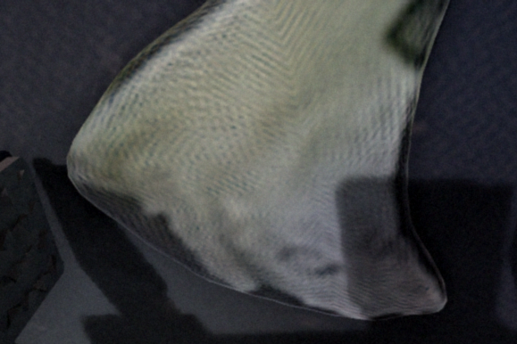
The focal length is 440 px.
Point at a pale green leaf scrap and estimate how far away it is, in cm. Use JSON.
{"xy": [239, 107], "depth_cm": 6.2}
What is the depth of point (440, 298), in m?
0.09
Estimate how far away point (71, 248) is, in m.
0.09
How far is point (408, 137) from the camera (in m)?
0.07
